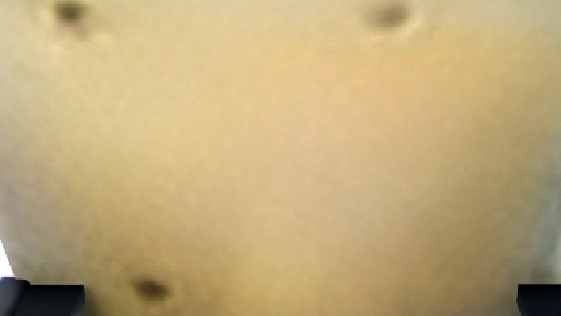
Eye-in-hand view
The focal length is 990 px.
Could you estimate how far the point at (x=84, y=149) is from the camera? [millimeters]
134 mm
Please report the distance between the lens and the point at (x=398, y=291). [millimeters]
141 mm
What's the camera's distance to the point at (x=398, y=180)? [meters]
0.134 m
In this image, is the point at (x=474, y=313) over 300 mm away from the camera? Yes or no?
No
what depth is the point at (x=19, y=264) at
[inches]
5.6 in
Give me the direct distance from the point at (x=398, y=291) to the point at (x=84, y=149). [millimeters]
48 mm
